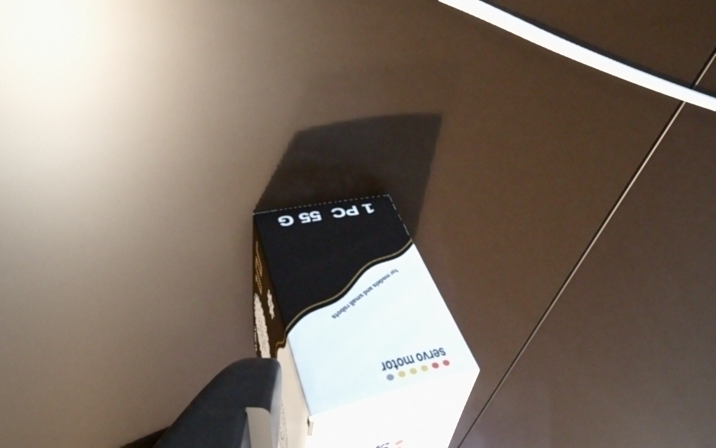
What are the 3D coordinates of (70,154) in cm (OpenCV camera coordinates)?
(-6.1, -1.5, 13.8)

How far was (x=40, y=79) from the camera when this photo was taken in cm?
12.5

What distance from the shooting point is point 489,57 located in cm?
15.4

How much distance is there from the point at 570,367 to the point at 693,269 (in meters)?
0.065

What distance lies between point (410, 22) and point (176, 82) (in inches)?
2.01

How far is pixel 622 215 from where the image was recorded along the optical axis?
217 millimetres

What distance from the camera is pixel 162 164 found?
5.80 inches

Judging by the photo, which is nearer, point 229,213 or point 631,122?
point 229,213

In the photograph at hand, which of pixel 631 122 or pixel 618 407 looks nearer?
pixel 631 122

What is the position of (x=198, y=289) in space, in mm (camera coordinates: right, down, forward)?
(-44, 18, 179)

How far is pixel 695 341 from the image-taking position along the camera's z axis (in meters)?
0.307

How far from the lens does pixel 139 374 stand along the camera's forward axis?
7.79 inches

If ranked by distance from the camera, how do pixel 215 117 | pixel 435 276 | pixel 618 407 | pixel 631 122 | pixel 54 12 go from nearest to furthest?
pixel 54 12, pixel 215 117, pixel 631 122, pixel 435 276, pixel 618 407

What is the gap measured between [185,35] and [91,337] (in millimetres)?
94

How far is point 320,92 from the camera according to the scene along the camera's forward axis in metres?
0.147

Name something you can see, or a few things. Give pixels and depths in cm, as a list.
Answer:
- white cable (546, 40): 15.1 cm

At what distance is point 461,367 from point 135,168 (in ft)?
0.273

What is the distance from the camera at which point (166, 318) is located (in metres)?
0.184
